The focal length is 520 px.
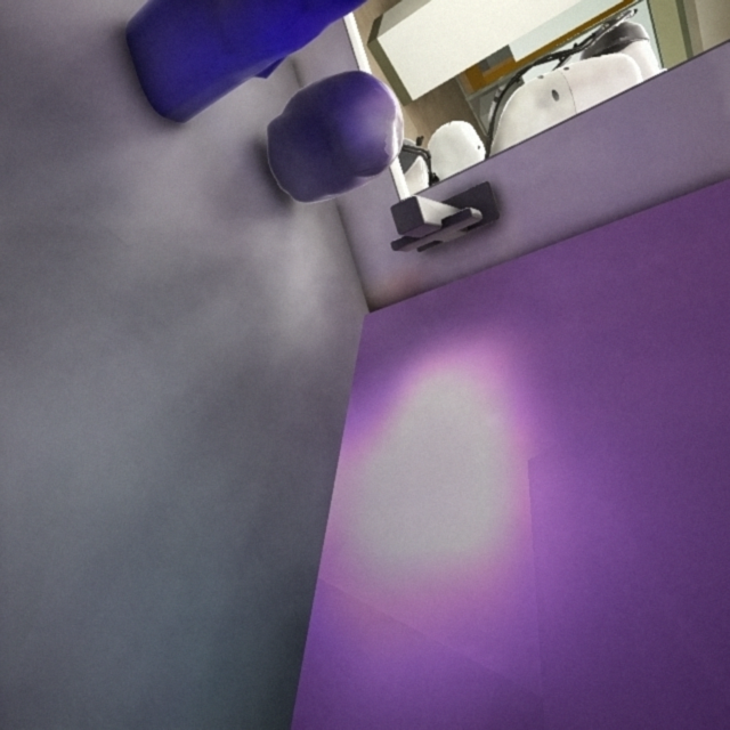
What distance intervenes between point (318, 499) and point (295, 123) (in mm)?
203

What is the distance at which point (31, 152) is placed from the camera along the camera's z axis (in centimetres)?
18.9

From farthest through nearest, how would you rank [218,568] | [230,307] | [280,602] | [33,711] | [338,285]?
[338,285]
[230,307]
[280,602]
[218,568]
[33,711]

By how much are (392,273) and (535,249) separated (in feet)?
0.310

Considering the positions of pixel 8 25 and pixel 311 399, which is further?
pixel 311 399

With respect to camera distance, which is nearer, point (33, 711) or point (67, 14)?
point (33, 711)

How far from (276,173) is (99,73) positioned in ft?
0.331

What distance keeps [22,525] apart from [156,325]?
8.8cm

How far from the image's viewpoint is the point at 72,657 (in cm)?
15.8

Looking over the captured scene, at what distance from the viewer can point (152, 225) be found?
226 mm

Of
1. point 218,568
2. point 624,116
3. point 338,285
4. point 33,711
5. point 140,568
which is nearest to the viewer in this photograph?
point 33,711

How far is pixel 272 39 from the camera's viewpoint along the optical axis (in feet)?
0.675

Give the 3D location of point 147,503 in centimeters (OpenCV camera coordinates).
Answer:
(-7.9, 5.0, 19.1)

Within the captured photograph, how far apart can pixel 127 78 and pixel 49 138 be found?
0.061m

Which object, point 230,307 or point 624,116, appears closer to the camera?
point 230,307

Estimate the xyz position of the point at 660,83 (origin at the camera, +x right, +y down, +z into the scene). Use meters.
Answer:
(0.151, -0.143, 0.267)

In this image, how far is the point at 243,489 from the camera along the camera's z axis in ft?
0.754

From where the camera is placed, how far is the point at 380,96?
269 mm

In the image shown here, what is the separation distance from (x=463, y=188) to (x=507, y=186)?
27 millimetres

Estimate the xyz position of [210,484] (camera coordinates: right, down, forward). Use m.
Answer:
(-0.064, 0.049, 0.216)

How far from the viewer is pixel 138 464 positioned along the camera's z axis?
192mm

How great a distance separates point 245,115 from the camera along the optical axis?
305 millimetres

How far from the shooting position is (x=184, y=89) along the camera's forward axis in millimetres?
234
